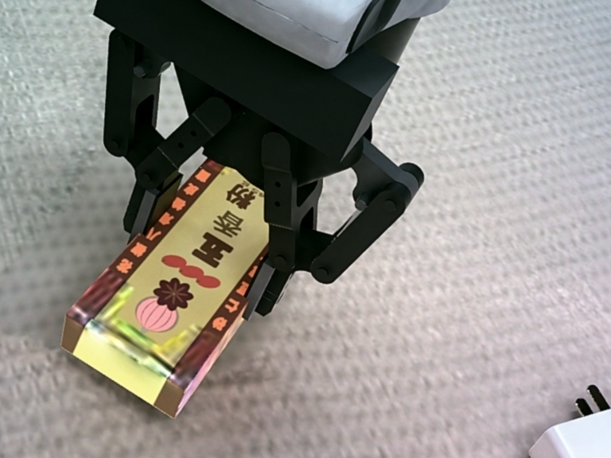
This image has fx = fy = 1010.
What depth would a depth sensor at the camera report for the spot at (110, 60)?
[1] 598mm
[2] 403mm
[3] 271mm
[4] 888mm
2
Roughly how much farther back than the spot at (247, 11) is the spot at (45, 229)?
[1] 464mm
[2] 213mm
[3] 98mm
2
checking depth order, the spot at (265, 137) or the spot at (233, 200) nearer the camera?
[1] the spot at (233, 200)
[2] the spot at (265, 137)
2
What is the depth value of the spot at (602, 291)?
[1] 267mm
[2] 1160mm
[3] 557mm
3
How far is the spot at (602, 291) from the spot at (265, 137)?
[1] 491mm
[2] 137mm
[3] 260mm
[4] 930mm
3
what depth is the spot at (225, 196) at
[1] 472mm
[2] 953mm
1
